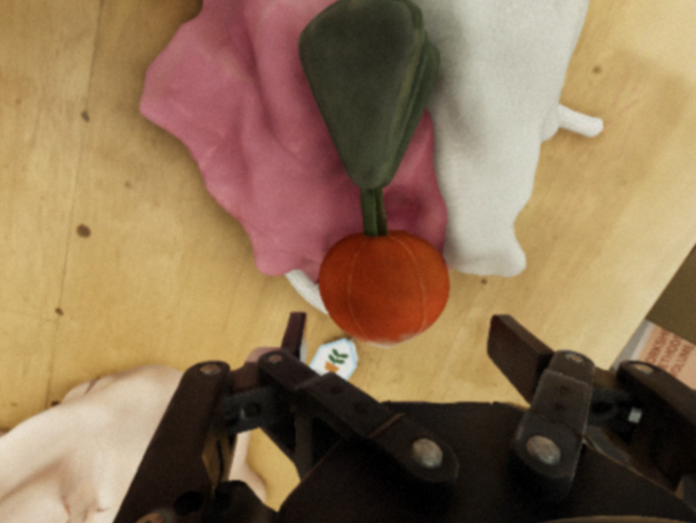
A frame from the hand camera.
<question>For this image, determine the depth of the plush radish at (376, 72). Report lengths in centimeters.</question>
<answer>15.9 cm</answer>
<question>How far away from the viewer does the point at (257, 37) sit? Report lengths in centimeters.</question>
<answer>18.8 cm</answer>
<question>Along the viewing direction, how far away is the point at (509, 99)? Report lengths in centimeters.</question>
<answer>17.4 cm</answer>
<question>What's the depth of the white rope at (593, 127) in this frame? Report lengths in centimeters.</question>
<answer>23.7 cm</answer>
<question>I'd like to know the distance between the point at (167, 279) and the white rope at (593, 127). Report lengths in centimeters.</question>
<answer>32.0 cm</answer>
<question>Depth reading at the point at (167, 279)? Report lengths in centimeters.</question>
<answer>26.2 cm</answer>
